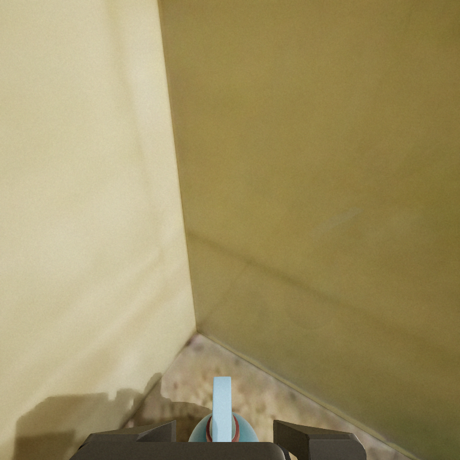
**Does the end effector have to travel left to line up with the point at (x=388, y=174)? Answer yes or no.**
No

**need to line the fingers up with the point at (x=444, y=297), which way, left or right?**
right

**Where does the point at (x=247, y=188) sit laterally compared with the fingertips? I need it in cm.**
That's 1.8 centimeters to the right.

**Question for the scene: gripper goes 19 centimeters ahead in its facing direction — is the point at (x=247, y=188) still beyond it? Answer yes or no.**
No

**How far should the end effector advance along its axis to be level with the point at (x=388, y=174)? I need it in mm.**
Still 14 millimeters.

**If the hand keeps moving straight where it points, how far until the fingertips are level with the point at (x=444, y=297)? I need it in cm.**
Looks like 5.2 centimeters.

